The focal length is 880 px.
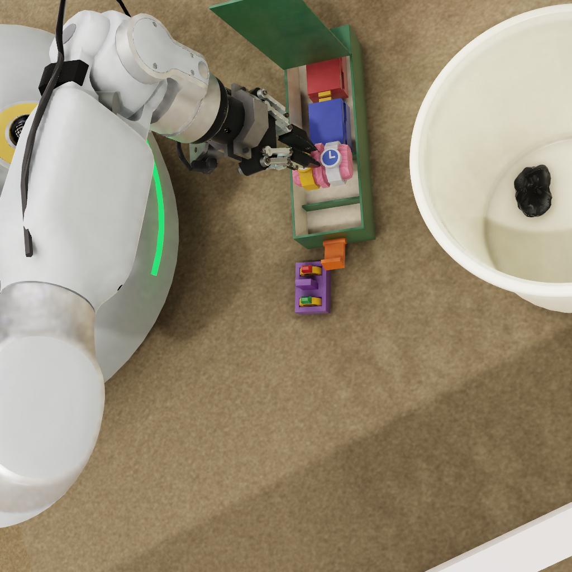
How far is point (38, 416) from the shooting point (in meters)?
0.545

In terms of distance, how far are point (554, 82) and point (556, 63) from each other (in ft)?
0.127

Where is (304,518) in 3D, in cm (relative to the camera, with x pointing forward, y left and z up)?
(103.6, -2.1, -27.4)

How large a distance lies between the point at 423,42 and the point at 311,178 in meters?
0.242

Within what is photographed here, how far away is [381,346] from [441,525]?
0.213 m

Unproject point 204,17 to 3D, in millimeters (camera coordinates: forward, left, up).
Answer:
(1226, 113, 374)

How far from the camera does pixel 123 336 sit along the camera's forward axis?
105.2 centimetres

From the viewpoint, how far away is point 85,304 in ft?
2.087

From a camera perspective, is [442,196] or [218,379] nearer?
[442,196]

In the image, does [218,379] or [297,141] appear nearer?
[297,141]

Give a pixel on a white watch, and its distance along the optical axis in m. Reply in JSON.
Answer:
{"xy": [328, 160], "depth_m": 1.011}

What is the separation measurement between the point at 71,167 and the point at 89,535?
24.93 inches

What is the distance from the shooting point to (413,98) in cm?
109.0

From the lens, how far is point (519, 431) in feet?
3.176

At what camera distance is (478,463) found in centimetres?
97.7

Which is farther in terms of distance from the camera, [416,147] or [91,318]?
[416,147]

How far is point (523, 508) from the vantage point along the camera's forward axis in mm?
951

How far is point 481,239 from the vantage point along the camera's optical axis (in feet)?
3.281
